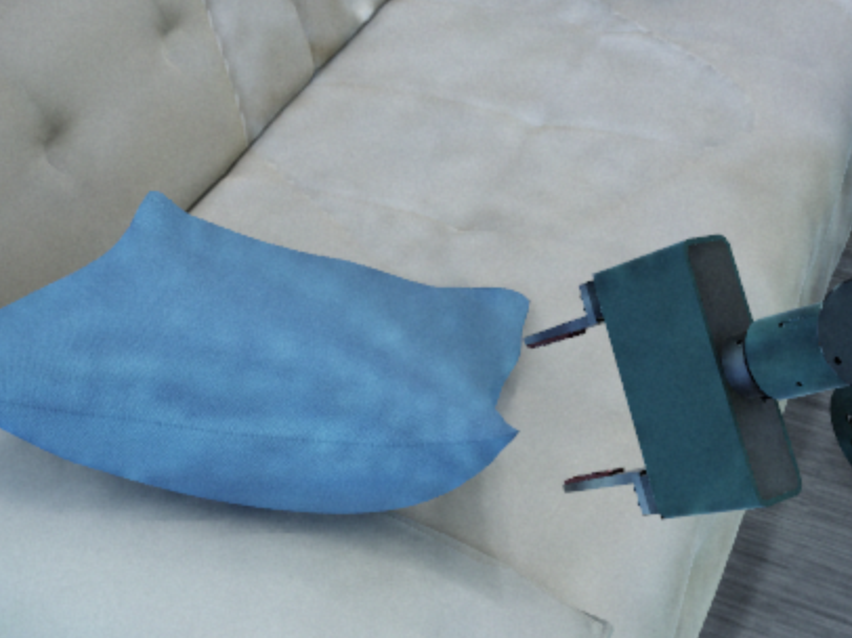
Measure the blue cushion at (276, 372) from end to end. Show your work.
Physical span ≈ 37.8 cm
Opposite edges: (16, 300), (513, 438)
Span in pixels = √((513 - 16)² + (438 - 300)²) = 516 px
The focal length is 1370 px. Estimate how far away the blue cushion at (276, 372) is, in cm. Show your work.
Distance from the camera = focal length × physical span / span in pixels = 1370 × 37.8 / 516 = 100.4 cm
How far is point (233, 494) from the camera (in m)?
0.98
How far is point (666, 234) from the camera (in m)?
1.40
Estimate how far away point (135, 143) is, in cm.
145.3
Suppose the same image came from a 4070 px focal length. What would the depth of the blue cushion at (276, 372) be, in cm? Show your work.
Distance from the camera = focal length × physical span / span in pixels = 4070 × 37.8 / 516 = 298.2 cm
